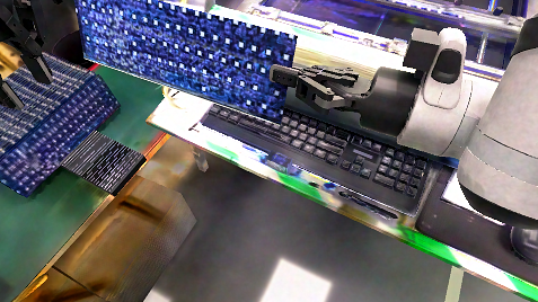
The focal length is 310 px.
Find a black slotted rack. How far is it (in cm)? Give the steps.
Location: (106, 159)
Endpoints: (91, 183), (115, 140)
Size in pixels = sqrt((115 - 91)^2 + (183 - 140)^2) = 49 px
Actual size: about 14.0 cm
Distance = focal length * actual size / size in pixels = 310 * 14.0 / 49 = 88.6 cm
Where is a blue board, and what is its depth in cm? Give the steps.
Location: (114, 29)
Endpoints: (167, 86), (187, 7)
Size in pixels = sqrt((187 - 167)^2 + (86 - 7)^2) = 81 px
Actual size: about 12.5 cm
Distance = focal length * actual size / size in pixels = 310 * 12.5 / 81 = 47.8 cm
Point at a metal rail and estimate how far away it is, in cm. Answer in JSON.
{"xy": [500, 24], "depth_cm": 57.5}
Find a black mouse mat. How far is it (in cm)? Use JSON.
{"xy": [461, 223], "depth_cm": 52.0}
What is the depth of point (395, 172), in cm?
56.2
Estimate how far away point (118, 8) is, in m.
0.47
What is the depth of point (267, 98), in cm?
43.4
